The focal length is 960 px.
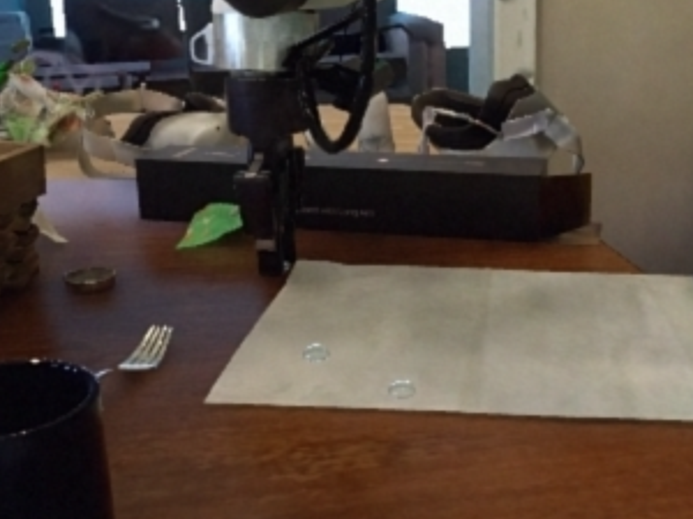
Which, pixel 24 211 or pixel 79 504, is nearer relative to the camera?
pixel 79 504

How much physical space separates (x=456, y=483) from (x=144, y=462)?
0.177 metres

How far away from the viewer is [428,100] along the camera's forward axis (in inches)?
45.84

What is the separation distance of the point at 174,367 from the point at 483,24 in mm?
2122

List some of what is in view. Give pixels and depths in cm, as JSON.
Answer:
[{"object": "long black box", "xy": [403, 192], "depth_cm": 95.7}, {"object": "dark blue mug", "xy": [31, 504], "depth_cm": 39.3}, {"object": "white paper sheet", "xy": [631, 335], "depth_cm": 69.9}]

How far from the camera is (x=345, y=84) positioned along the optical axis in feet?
2.477

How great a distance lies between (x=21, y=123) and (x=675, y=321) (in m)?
1.031

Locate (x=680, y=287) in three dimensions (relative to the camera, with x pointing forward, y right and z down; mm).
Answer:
(795, 280, 23)

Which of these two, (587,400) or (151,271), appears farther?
(151,271)

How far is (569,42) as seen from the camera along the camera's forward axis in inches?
103.34

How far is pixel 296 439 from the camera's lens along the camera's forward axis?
57.2 cm

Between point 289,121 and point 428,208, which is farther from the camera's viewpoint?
point 428,208

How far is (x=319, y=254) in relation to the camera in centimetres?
91.9

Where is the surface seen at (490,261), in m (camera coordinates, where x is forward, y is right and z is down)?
(0.883, 0.134, 0.002)

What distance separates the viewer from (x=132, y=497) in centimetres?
51.9

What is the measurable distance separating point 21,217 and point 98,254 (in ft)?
0.379

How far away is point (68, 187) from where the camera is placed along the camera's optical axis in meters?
1.218

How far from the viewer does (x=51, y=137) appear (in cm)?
136.8
